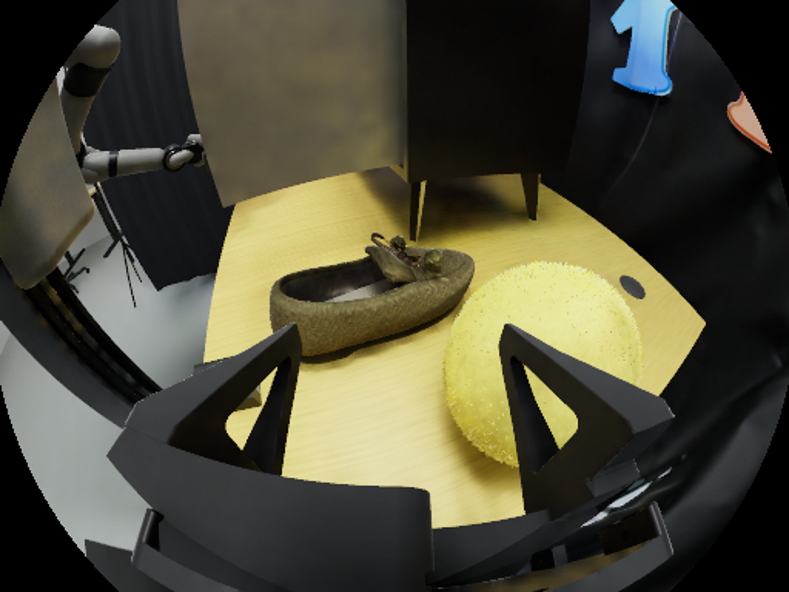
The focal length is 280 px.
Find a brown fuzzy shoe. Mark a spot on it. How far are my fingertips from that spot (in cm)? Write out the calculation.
Where the fingertips would meet: pixel (401, 336), depth ≈ 11.7 cm
Brown fuzzy shoe: pixel (399, 302), depth ≈ 26.4 cm
Forward = object depth − fingertip depth = 26.4 − 11.7 = 14.7 cm
Right of the fingertips ≈ 0.2 cm
Down from the fingertips ≈ -1.0 cm
Distance = √(forward² + right² + down²) = √(14.7² + 0.2² + (-1.0)²) = 14.7 cm
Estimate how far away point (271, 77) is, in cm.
21.2
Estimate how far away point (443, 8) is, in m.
0.19
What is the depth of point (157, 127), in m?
0.85
